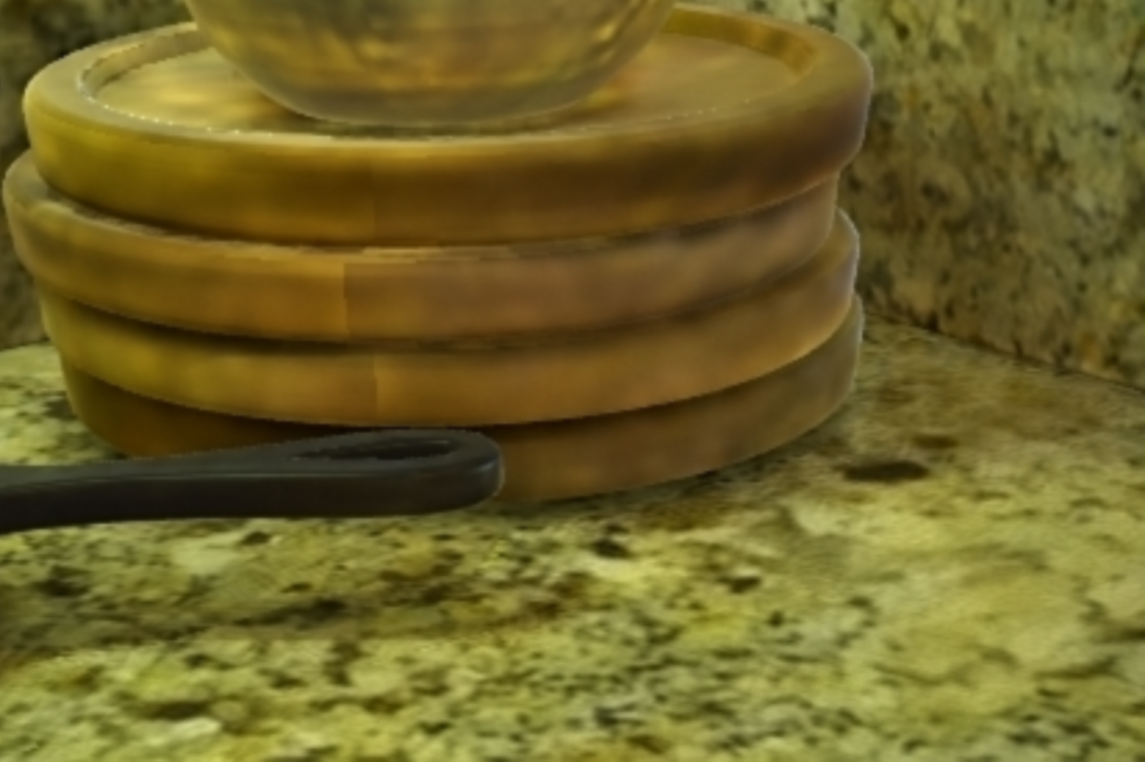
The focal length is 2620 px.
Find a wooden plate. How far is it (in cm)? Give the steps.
Location: (109, 278)
Edge pixels: (14, 241), (800, 263)
Span in pixels = √((800 - 14)² + (263 - 241)²) = 786 px
Real span ≈ 16.7 cm
Distance = focal length · real span / span in pixels = 2620 · 16.7 / 786 = 55.7 cm
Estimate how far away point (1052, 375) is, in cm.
61.9
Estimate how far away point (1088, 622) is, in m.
0.48
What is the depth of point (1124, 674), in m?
0.46
